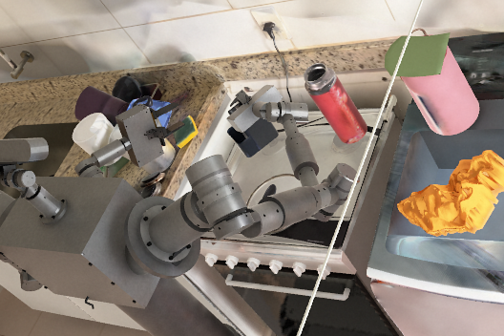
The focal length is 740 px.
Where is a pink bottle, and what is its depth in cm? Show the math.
Pixel: (452, 114)
Opposite edges: (419, 108), (467, 81)
Span in the image = sqrt((467 - 419)^2 + (108 - 81)^2) = 55 px
Physical span: about 12.2 cm
Depth = focal length * physical span / span in the image = 740 * 12.2 / 55 = 164.1 cm
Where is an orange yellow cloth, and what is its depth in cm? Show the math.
Pixel: (476, 181)
Opposite edges: (449, 180), (481, 228)
Span in the image = sqrt((481 - 449)^2 + (228 - 180)^2) = 58 px
Physical span: about 13.3 cm
Depth = focal length * physical span / span in the image = 740 * 13.3 / 58 = 169.7 cm
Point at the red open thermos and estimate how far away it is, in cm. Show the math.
Pixel: (320, 90)
Opposite edges: (321, 111), (348, 94)
Span in the image = sqrt((348 - 321)^2 + (111 - 94)^2) = 32 px
Physical span: about 8.6 cm
Depth = focal length * physical span / span in the image = 740 * 8.6 / 32 = 198.9 cm
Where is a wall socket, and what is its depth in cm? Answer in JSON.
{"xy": [282, 33], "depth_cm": 217.4}
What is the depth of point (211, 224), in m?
1.316
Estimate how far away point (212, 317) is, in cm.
184.5
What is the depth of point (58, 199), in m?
1.531
